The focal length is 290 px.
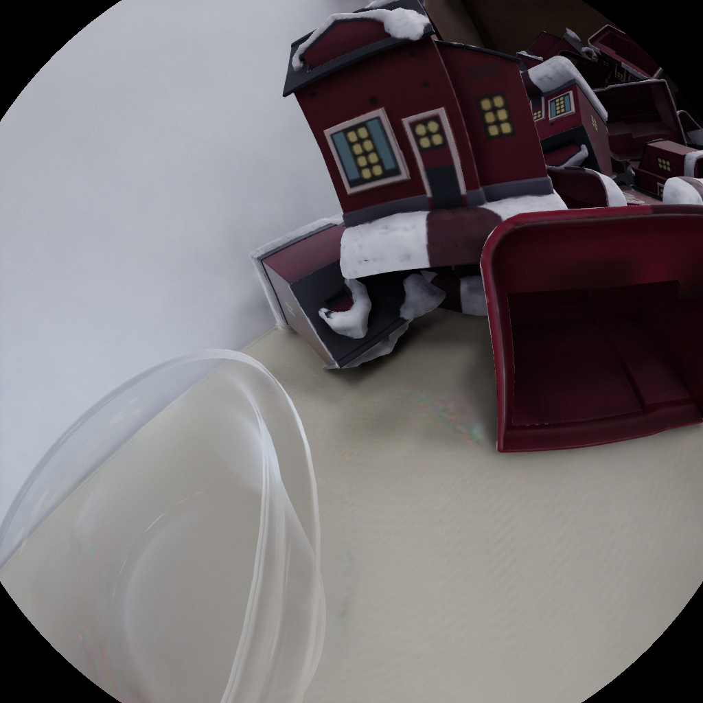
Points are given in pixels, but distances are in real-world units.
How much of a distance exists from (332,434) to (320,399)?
2.7cm

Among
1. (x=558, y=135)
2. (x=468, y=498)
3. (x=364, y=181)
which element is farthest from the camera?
(x=558, y=135)

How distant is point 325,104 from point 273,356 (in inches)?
6.28

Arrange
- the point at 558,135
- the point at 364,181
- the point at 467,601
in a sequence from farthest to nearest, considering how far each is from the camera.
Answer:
the point at 558,135 → the point at 364,181 → the point at 467,601

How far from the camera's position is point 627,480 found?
0.05 metres

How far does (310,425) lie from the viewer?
0.13m

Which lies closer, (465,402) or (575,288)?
(575,288)

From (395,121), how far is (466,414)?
4.32 inches

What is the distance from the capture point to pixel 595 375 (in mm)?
83

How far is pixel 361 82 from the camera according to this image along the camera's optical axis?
69 mm

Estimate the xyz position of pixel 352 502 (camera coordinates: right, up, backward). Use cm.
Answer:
(0.0, -5.1, -8.8)

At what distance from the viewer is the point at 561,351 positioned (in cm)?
10.1

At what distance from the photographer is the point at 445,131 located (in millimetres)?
72

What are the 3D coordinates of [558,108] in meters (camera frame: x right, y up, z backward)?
(0.155, 0.182, -0.121)

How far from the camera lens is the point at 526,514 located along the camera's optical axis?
6.3cm

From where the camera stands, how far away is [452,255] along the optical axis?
3.29 inches

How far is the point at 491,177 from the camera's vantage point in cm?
7.9

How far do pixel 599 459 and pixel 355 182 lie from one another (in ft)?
0.42

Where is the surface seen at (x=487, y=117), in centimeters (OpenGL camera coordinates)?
(4.5, 7.7, -6.6)

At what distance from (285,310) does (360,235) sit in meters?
0.10

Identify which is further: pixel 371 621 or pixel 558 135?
pixel 558 135

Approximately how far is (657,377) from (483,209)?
91 millimetres

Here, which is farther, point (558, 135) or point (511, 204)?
point (558, 135)
